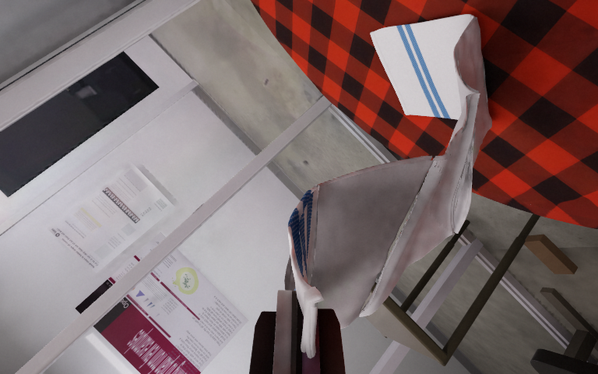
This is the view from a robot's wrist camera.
- Say which is more distant from the camera: the white cloth at (327, 252) or the point at (396, 320).
= point at (396, 320)
- Say which is more distant from the camera: the point at (447, 38) or the point at (347, 288).
= point at (447, 38)
- Say which is more distant from the camera: the point at (158, 5) or the point at (554, 122).
= point at (158, 5)
- Tell me how far into the scene the point at (413, 21) sits, measured from the camera. (Unit: millimeters) Digits only.
= 402
